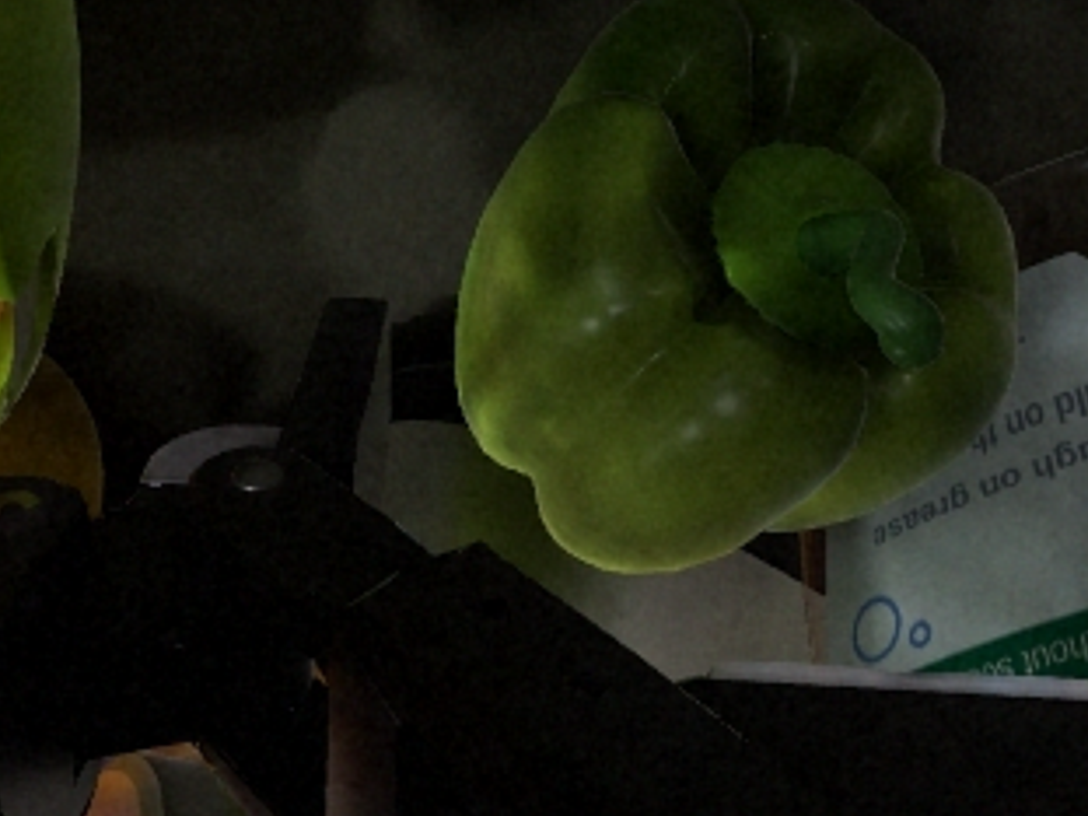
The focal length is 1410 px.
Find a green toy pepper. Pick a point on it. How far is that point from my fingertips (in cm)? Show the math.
Where the fingertips would meet: at (737, 356), depth ~ 17.5 cm
Green toy pepper: at (683, 183), depth ~ 18.4 cm
Ahead = object depth - fingertip depth = 18.4 - 17.5 = 0.9 cm
Right of the fingertips ~ -0.5 cm
Down from the fingertips ~ -2.2 cm
Total distance = sqrt(ahead**2 + right**2 + down**2) = sqrt(0.9**2 + (-0.5)**2 + (-2.2)**2) = 2.4 cm
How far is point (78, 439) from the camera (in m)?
0.276
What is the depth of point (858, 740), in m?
0.094
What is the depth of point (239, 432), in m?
0.133
